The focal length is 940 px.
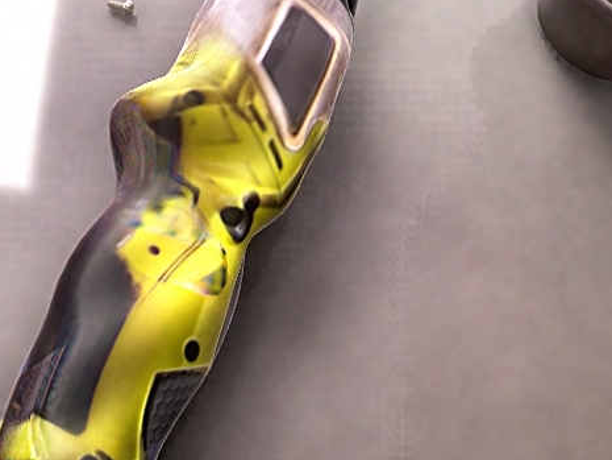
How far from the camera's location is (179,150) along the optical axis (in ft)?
0.908

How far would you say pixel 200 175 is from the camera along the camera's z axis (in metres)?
0.279

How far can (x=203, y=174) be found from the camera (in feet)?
0.917

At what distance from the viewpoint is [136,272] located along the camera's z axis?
0.865 feet

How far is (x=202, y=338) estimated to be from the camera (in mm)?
271

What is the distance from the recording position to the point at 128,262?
10.39 inches

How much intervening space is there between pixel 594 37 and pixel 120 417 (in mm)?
238

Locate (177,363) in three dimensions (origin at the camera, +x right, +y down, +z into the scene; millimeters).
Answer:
(-36, 37, 263)

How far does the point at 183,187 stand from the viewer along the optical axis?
0.904ft

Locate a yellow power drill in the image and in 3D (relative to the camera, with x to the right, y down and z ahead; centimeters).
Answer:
(180, 174), at (-3.6, -1.6, 27.6)

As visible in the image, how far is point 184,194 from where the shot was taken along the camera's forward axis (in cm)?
27.5

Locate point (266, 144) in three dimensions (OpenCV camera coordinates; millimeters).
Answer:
(-12, -26, 289)
